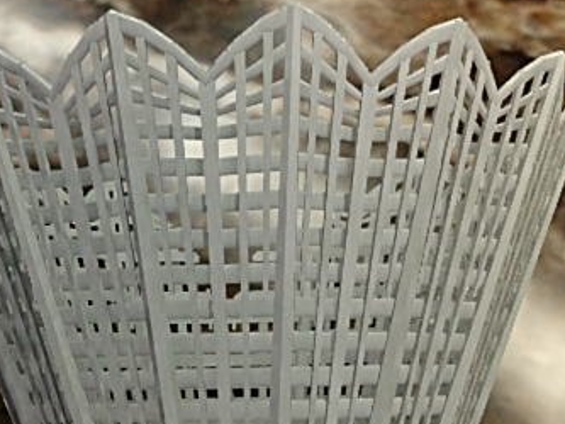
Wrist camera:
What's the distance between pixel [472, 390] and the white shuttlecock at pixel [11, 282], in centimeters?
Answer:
3.9
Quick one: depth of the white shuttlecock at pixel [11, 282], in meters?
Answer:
0.084
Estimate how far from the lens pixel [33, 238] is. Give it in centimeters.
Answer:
7.9
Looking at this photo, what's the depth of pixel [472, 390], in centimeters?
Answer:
9.0
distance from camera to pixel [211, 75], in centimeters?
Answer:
7.3
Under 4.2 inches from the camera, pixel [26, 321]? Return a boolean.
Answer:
True
